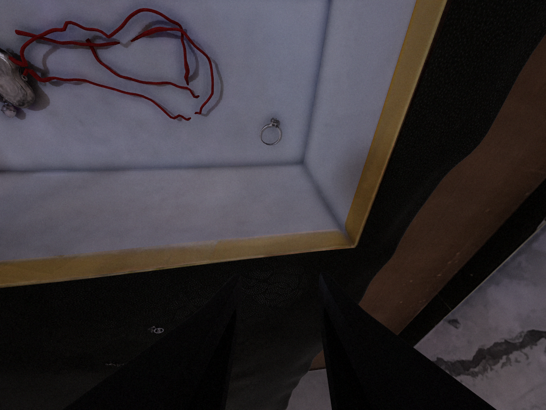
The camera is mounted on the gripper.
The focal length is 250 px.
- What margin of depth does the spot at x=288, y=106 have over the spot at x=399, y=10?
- 3.8 inches
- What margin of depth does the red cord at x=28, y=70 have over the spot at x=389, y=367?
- 4.1 inches
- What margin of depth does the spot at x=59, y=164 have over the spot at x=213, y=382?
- 4.3 inches
